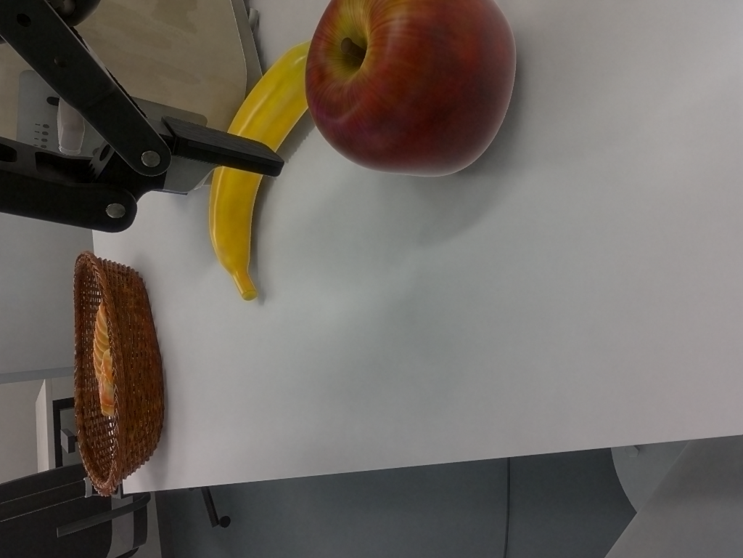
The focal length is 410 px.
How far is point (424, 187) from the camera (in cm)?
21.0
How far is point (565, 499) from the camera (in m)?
0.899
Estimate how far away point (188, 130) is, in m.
0.132
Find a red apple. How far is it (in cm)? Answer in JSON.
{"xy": [415, 54], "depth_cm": 12.9}
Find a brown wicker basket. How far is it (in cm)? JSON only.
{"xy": [131, 442], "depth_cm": 48.8}
